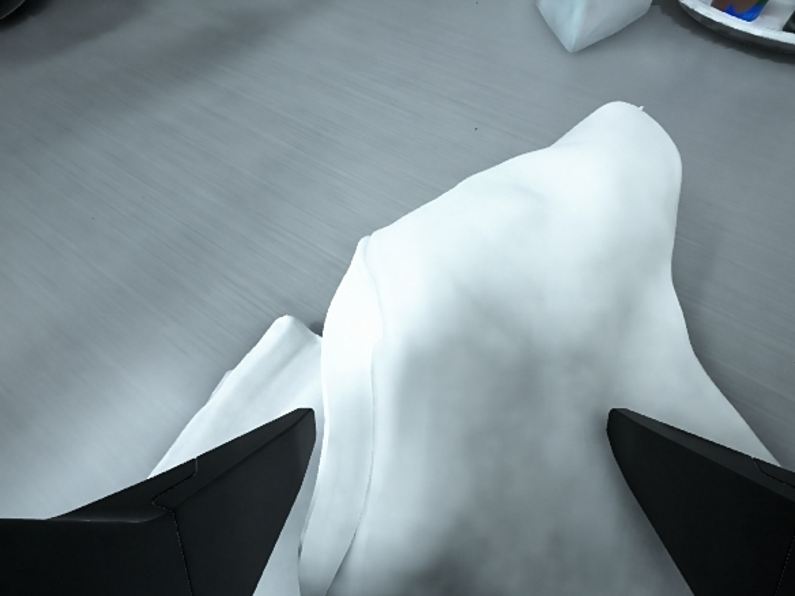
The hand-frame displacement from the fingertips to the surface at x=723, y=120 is 20 centimetres right, 13 centimetres up and 19 centimetres forward.
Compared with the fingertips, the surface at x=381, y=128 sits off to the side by 4 centimetres left.
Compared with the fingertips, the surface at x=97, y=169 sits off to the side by 22 centimetres left.
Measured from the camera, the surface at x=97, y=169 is 23 centimetres away.
